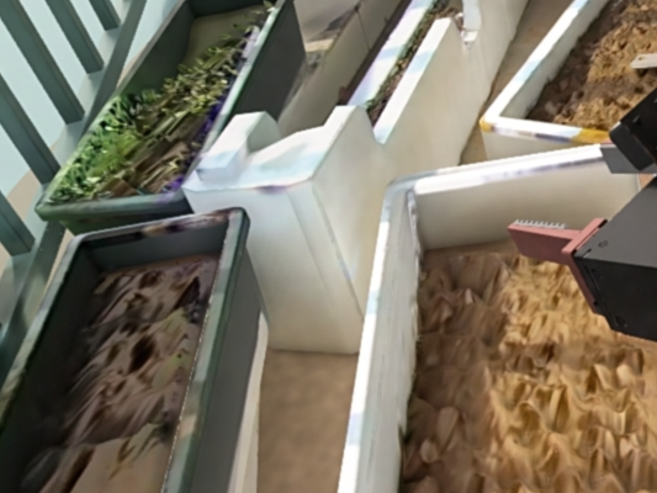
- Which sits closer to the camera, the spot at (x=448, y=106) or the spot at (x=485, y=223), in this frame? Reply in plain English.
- In the depth comparison of the spot at (x=448, y=106) and the spot at (x=485, y=223), the closer one is the spot at (x=485, y=223).
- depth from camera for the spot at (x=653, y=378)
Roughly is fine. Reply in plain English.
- The depth of the spot at (x=653, y=378) is 63 centimeters.
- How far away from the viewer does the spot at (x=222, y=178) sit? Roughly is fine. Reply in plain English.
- The spot at (x=222, y=178) sits 77 centimeters from the camera.
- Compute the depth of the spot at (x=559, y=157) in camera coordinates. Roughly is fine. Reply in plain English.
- The range from the camera to the spot at (x=559, y=157) is 73 centimeters.
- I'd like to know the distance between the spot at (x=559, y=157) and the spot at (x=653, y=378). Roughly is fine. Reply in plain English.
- distance from the spot at (x=559, y=157) to the spot at (x=653, y=378) is roughly 21 centimeters
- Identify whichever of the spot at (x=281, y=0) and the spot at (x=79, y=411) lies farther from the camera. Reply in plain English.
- When the spot at (x=281, y=0) and the spot at (x=79, y=411) are compared by camera distance, the farther is the spot at (x=281, y=0).
